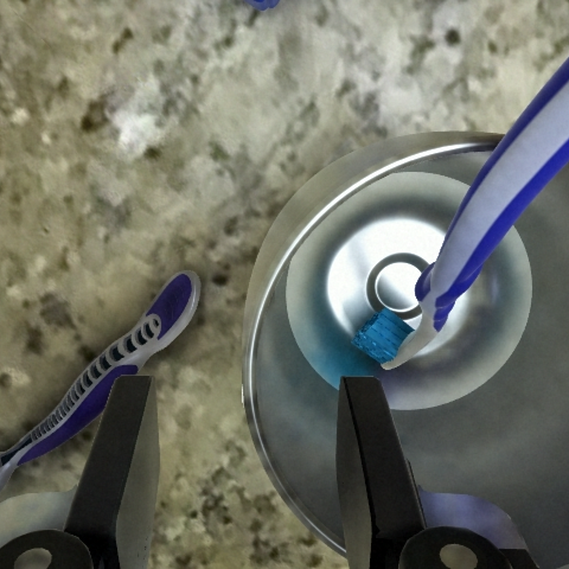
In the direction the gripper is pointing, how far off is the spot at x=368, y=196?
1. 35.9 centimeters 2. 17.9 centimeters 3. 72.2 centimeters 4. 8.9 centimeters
4
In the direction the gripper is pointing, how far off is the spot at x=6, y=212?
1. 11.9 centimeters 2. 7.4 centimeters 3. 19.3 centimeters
1
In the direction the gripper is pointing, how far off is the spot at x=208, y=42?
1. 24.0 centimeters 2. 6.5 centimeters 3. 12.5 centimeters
3
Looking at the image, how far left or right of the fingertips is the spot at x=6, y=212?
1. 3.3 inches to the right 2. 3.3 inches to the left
2
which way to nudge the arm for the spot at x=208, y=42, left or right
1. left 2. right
1
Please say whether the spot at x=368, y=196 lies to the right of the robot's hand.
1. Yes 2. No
1
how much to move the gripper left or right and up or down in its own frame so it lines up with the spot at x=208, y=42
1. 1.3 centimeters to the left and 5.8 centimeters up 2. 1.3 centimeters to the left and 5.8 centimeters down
1
